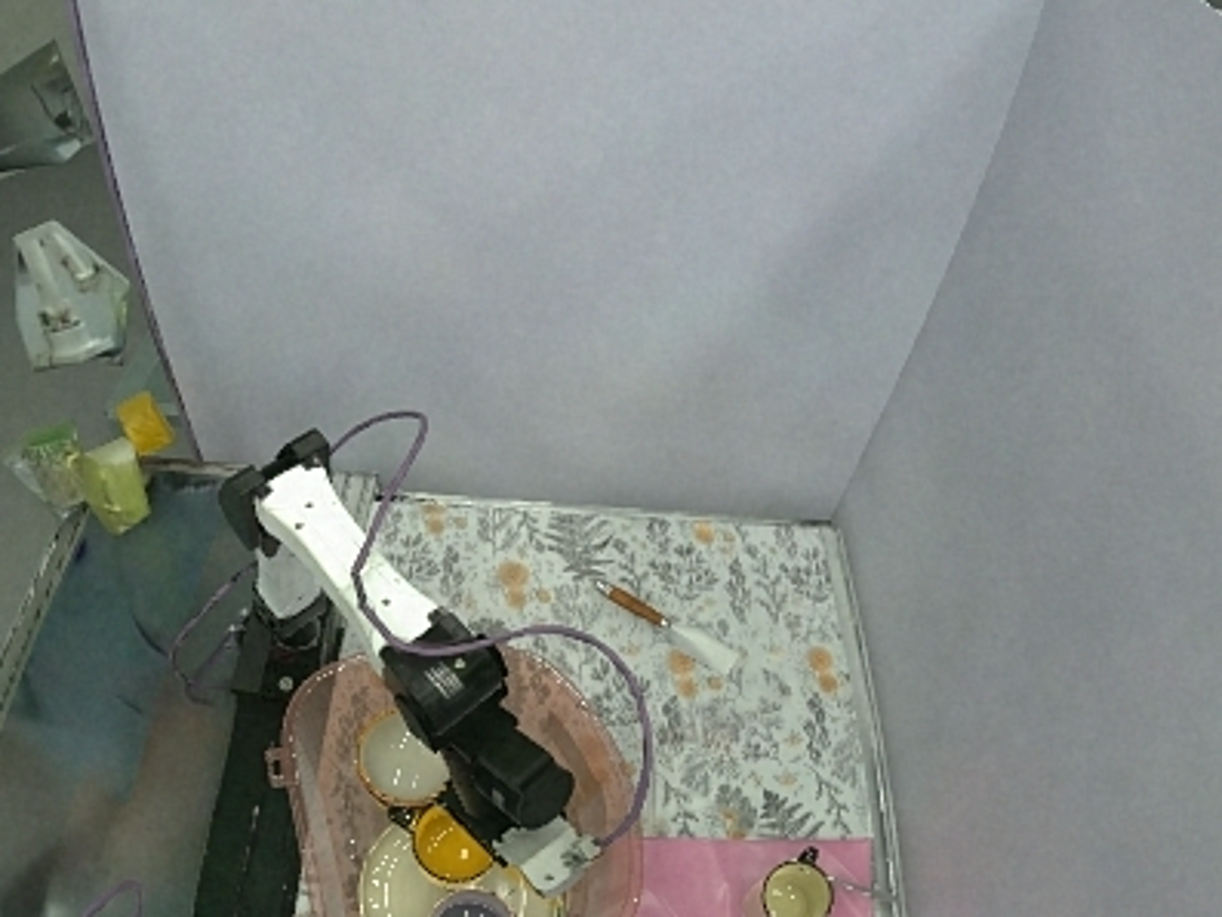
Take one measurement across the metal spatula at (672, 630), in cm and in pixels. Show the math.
Real size: about 22.5 cm
Opposite edges: (594, 583), (732, 666)
Size in pixels = sqrt((732 - 594)^2 + (666 - 583)^2) = 161 px
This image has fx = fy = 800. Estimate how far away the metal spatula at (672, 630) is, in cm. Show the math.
Distance = focal length * real size / size in pixels = 800 * 22.5 / 161 = 111.8 cm
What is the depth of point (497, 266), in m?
0.967
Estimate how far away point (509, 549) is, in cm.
116.7
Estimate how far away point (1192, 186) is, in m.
0.465
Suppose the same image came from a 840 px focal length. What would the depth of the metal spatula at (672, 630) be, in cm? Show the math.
Distance = focal length * real size / size in pixels = 840 * 22.5 / 161 = 117.4 cm
